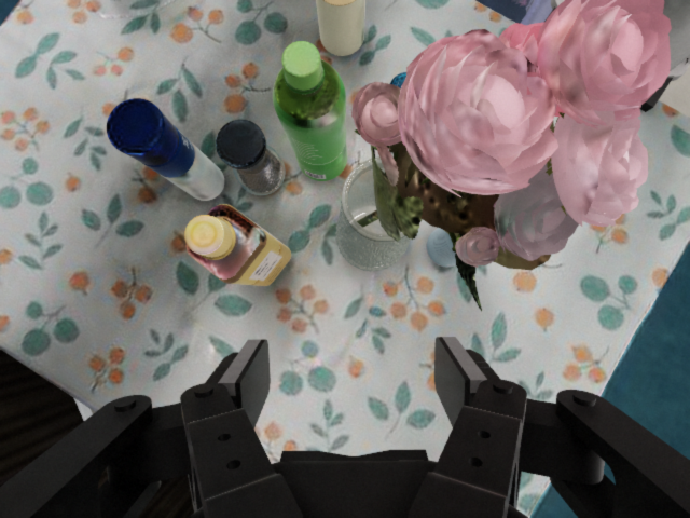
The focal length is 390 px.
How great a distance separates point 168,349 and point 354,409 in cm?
23.7

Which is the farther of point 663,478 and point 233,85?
point 233,85

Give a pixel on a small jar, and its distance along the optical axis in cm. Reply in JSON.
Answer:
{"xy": [256, 179], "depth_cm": 43.7}

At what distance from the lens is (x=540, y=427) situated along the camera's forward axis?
0.320 ft

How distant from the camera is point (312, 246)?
1.592 ft

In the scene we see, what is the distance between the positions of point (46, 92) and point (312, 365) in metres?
0.494

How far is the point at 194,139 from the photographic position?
1.643 feet

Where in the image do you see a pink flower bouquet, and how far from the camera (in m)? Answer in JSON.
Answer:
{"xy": [475, 144], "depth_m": 0.150}

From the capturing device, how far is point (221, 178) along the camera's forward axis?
0.479 meters

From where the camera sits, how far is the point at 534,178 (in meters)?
0.179

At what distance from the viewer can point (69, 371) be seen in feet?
1.561

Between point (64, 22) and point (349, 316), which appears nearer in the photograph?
point (349, 316)

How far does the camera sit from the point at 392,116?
204 millimetres

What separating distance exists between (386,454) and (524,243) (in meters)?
0.158

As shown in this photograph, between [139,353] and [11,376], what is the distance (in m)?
0.784

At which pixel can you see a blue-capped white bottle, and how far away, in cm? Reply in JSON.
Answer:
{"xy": [207, 185], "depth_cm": 44.9}

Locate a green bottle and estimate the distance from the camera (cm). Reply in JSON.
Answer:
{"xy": [323, 149], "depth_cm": 38.3}

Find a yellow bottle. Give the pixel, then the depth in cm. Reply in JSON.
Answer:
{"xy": [270, 257], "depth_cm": 38.1}

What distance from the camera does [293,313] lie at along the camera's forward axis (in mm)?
478

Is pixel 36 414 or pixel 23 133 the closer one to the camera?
pixel 23 133

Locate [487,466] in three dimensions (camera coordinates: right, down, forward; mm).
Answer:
(25, 37, 69)

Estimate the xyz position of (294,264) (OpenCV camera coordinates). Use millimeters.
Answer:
(-62, 7, 483)
